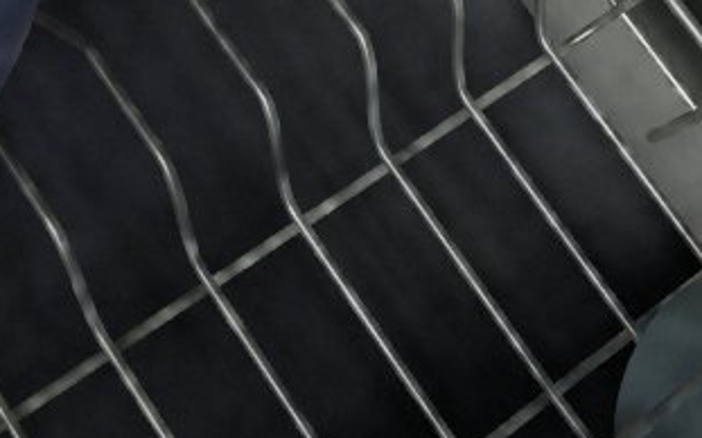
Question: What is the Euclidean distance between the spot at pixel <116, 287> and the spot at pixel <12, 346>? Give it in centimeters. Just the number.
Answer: 3.3

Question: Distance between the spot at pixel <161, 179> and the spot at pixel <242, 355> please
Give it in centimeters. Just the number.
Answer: 5.4

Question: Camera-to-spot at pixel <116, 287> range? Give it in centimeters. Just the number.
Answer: 32.7

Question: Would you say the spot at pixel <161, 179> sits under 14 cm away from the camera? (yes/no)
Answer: no

